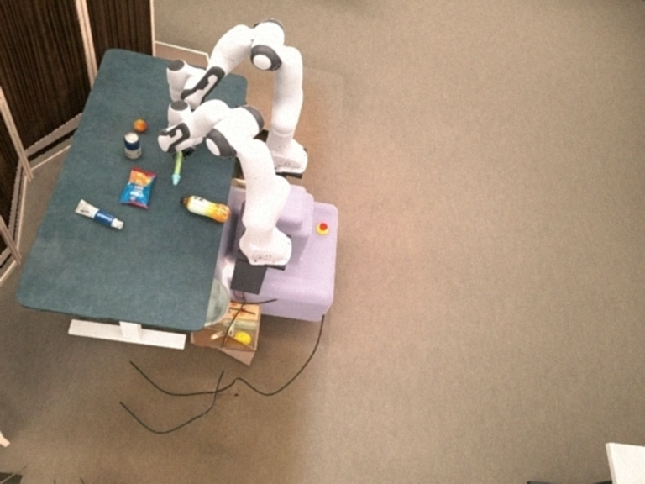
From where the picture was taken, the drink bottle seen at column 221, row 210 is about 2.37 m away.
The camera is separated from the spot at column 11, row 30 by 2.37 m.
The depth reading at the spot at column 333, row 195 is 3.52 m.
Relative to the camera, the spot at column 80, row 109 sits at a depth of 3.05 m.
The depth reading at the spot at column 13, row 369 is 2.60 m.
